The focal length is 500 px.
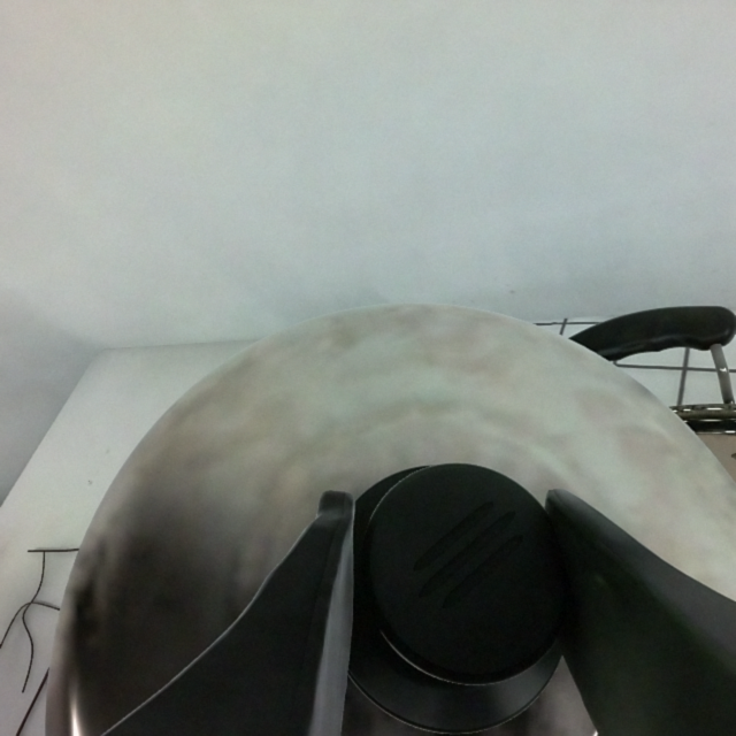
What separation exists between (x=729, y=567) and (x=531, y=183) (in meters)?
0.268

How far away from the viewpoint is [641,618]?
2.65 inches

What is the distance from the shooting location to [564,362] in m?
0.154

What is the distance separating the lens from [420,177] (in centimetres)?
35.6

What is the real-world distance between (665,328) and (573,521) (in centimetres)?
18.0

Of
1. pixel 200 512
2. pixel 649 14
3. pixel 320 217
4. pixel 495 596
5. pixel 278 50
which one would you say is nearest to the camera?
pixel 495 596

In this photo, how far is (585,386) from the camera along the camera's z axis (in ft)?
0.488

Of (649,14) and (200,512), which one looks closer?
(200,512)

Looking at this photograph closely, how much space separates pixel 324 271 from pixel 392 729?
439 millimetres

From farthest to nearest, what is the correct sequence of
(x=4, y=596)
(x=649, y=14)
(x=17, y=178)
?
(x=4, y=596), (x=17, y=178), (x=649, y=14)

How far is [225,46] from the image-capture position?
315mm

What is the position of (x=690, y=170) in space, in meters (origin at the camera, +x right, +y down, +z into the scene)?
(0.184, -0.112, 0.287)

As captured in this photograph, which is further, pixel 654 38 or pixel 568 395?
pixel 654 38

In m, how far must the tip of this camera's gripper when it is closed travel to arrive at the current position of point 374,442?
0.035

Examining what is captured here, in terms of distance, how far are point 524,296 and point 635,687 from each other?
393 mm

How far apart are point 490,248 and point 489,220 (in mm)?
31

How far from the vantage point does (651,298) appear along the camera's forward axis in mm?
387

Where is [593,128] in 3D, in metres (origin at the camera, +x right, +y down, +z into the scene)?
(0.127, -0.135, 0.284)

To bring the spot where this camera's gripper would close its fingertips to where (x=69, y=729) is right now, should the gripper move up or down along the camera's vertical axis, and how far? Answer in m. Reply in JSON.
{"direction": "down", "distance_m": 0.047}

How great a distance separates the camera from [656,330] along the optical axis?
23.0 centimetres

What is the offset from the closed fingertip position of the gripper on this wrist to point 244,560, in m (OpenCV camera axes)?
(-0.045, 0.013, 0.017)

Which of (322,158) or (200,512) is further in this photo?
(322,158)

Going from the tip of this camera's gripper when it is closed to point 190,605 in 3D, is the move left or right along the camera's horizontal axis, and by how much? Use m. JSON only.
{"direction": "left", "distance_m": 0.057}

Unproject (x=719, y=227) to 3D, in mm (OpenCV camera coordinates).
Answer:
(218, -88, 313)

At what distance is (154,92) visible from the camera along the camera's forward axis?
1.205 ft

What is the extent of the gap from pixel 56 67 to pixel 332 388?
39.6 centimetres

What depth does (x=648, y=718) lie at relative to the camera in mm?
65
